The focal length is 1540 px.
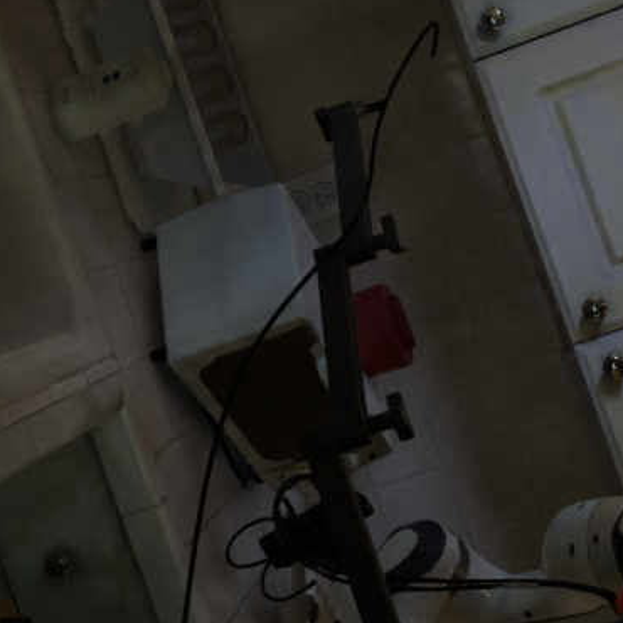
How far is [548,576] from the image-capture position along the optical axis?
167.0 centimetres

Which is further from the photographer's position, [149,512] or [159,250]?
[159,250]

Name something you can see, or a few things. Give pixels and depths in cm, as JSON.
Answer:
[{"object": "white dish rack", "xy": [133, 5], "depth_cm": 199.8}, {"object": "white bottle", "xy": [96, 90], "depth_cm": 181.3}]

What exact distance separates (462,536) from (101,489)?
2.453ft

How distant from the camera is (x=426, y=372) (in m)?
2.310

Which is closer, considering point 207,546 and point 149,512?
point 149,512

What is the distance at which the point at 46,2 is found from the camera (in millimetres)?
1944

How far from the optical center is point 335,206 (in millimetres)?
2297

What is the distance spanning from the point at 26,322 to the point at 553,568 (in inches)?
25.10

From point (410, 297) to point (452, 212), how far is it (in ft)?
0.461

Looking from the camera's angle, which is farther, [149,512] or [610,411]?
[610,411]

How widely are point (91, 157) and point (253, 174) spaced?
1.328ft

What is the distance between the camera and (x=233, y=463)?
2.052 metres

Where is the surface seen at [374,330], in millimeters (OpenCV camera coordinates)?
(83, 25, 2042)

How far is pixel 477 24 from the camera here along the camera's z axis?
1.929 meters

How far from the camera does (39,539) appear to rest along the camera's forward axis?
177.8 centimetres

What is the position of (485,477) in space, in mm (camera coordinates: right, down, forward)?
(260, 247, 2314)

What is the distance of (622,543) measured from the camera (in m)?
1.479
